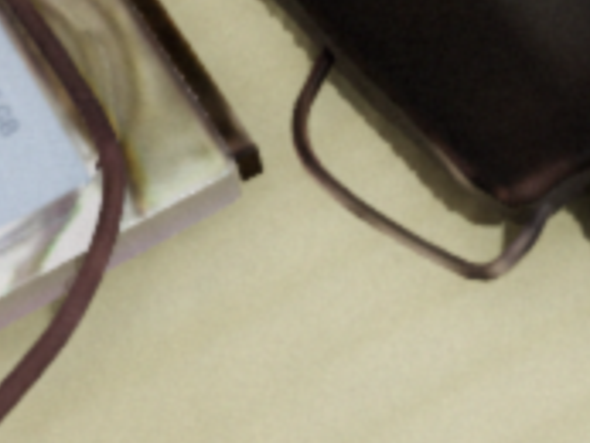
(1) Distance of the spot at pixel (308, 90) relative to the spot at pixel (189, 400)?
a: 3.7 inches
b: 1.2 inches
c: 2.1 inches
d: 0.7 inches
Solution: c: 2.1 inches
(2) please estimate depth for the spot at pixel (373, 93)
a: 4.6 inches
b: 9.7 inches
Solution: b: 9.7 inches
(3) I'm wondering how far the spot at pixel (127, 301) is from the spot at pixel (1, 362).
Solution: 0.8 inches.
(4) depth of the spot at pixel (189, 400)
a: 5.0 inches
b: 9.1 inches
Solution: b: 9.1 inches
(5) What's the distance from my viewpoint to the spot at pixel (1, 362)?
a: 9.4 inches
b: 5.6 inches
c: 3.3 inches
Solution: a: 9.4 inches
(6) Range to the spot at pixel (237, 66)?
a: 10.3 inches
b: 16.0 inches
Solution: a: 10.3 inches
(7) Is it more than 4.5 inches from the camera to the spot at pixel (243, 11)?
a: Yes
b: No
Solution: a: Yes
